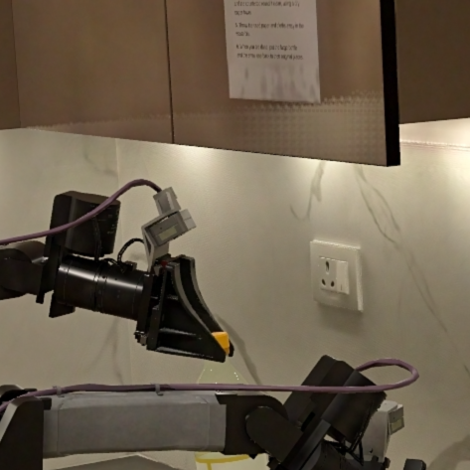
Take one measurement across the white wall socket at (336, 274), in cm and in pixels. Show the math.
Real span ≈ 8.7 cm
Edges: (336, 244), (336, 305)
Span in pixels = 305 - 244 = 61 px
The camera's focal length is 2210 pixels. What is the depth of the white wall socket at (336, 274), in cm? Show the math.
Depth = focal length · real span / span in pixels = 2210 · 8.7 / 61 = 315.2 cm
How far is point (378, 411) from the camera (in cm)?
221.5
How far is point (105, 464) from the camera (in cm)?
362.2
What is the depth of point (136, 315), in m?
2.475
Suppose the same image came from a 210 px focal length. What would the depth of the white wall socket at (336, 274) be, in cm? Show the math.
Depth = focal length · real span / span in pixels = 210 · 8.7 / 61 = 30.0 cm
